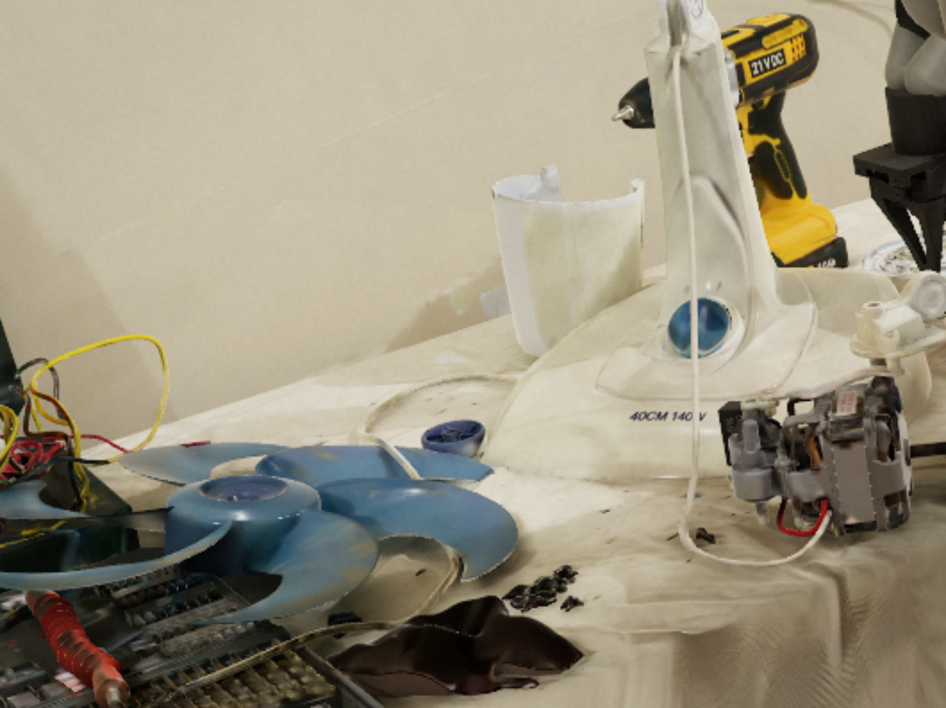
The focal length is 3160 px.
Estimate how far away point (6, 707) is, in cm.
194.0
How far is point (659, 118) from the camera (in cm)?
225.6
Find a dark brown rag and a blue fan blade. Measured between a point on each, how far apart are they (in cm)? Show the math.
Dark brown rag: pixel (486, 651), depth ≈ 191.2 cm
Blue fan blade: pixel (207, 523), depth ≈ 207.7 cm
Difference in the image plane ≈ 20.4 cm
Depth difference = 207.7 - 191.2 = 16.5 cm
Distance = √(difference in the image plane² + depth difference²) = √(20.4² + 16.5²) = 26.2 cm
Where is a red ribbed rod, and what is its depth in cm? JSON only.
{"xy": [68, 625], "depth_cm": 199.0}
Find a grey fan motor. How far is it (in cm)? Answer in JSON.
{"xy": [809, 468], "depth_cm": 203.3}
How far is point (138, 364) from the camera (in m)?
2.502
